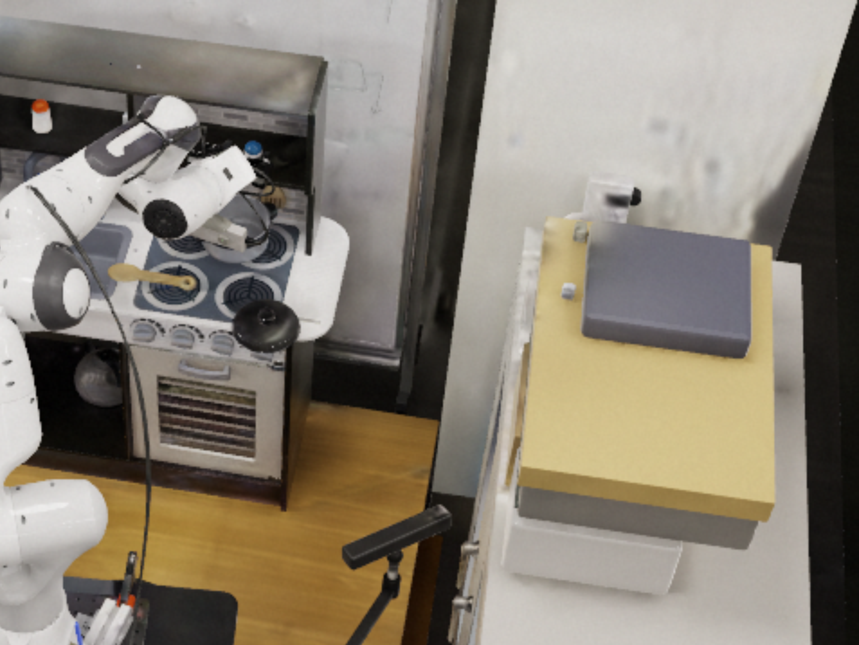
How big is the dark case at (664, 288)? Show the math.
Physical span: about 23.1 cm
Edges: (583, 277), (750, 300)
Span in pixels = sqrt((750 - 583)^2 + (300 - 277)^2) = 169 px
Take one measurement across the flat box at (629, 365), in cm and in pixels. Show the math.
Physical span: about 33.4 cm
Edges: (529, 356), (774, 380)
Span in pixels = sqrt((774 - 529)^2 + (380 - 356)^2) = 246 px
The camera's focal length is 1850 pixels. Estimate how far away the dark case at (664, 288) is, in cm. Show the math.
Depth = focal length * physical span / span in pixels = 1850 * 23.1 / 169 = 252.9 cm
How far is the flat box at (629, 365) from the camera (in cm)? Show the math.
Depth = focal length * physical span / span in pixels = 1850 * 33.4 / 246 = 251.2 cm
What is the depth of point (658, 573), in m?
2.579
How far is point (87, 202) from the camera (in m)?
2.639
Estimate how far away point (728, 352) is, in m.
2.532
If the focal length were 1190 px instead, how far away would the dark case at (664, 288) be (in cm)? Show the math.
Depth = focal length * physical span / span in pixels = 1190 * 23.1 / 169 = 162.7 cm
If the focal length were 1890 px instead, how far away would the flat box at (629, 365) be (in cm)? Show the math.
Depth = focal length * physical span / span in pixels = 1890 * 33.4 / 246 = 256.6 cm
